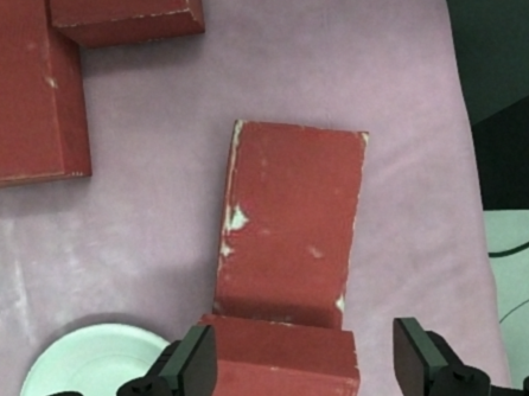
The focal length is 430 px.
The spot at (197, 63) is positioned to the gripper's left.
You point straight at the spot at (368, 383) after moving 2 in to the right and 6 in down.
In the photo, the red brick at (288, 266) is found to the left of the gripper.
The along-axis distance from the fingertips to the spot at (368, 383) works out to 9 in.
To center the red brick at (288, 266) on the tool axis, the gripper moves 1 in to the left and 1 in down.
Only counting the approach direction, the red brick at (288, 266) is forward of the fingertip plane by 8 in.
